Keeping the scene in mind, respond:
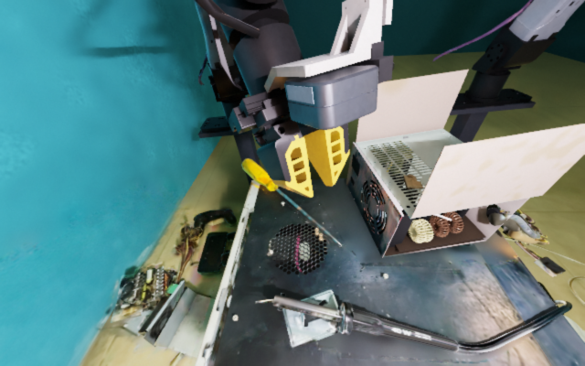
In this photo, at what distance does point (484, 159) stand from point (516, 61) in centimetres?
46.8

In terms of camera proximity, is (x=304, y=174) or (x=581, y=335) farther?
(x=581, y=335)

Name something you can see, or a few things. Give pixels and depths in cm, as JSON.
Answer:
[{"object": "power supply circuit board", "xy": [135, 298], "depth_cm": 57.9}, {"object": "soldering iron cord", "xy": [519, 331], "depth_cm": 19.6}, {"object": "dark rectangular box", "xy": [210, 267], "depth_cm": 70.6}, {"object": "yellow handled screwdriver", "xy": [256, 171], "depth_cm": 38.4}]

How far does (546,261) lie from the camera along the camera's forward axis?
289 mm

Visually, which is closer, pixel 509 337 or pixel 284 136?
pixel 284 136

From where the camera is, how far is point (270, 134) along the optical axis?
0.172m

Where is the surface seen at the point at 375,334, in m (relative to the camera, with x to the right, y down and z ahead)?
(0.077, 0.141, 0.192)

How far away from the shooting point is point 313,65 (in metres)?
0.100

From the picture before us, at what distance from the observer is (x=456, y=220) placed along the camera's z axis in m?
0.265

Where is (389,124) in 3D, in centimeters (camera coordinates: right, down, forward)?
(14.3, -8.5, 30.3)

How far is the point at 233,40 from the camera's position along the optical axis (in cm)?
17.6

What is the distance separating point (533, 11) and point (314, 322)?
0.640m

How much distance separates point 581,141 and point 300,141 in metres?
0.227

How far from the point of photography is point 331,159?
19.3 centimetres

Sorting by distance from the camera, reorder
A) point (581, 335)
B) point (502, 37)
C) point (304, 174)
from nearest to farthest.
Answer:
point (304, 174) → point (502, 37) → point (581, 335)

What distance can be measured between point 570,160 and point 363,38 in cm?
22.6

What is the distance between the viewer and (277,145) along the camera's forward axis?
159 millimetres

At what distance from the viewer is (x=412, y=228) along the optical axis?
0.266 m
